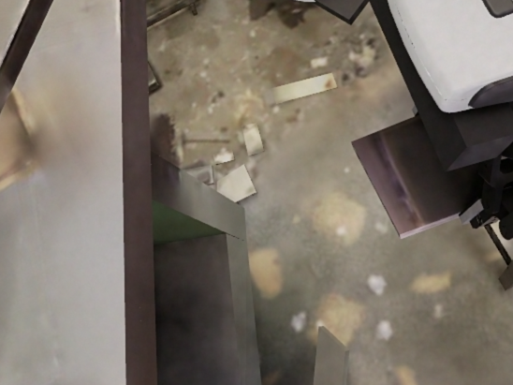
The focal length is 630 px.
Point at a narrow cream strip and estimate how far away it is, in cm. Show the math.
Location: (289, 93)
Edges: (273, 96), (335, 80)
Size in the image = sqrt((335 - 273)**2 + (96 - 80)**2) = 64 px
Physical size ~ 13.3 cm
Depth = focal length * physical size / size in the image = 630 * 13.3 / 64 = 130.9 cm
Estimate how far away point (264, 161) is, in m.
1.29
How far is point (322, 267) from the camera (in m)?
1.21
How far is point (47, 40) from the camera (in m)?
0.46
